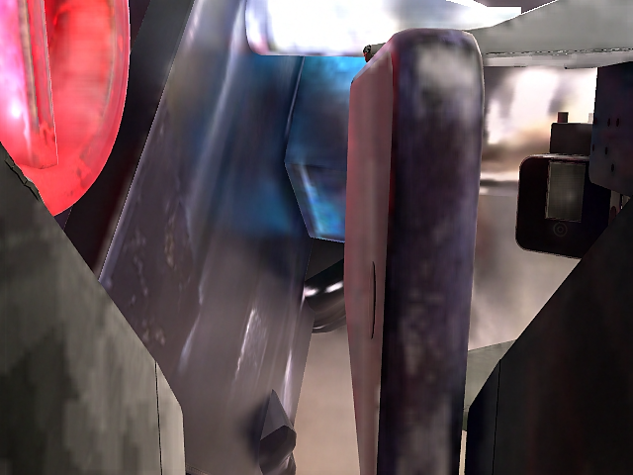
Question: Does the extended centerline of the gripper come within 5 centimetres of the spot at pixel (526, 194)? (Y/N)
Answer: N

Question: The spot at pixel (104, 224): nearer than 60 centimetres to the end effector's fingertips? (Y/N)
Answer: Y

Question: In the image from the wrist camera, what shift lines the gripper up on the spot at pixel (606, 185)?
Answer: right by 9.6 centimetres and up by 1.7 centimetres

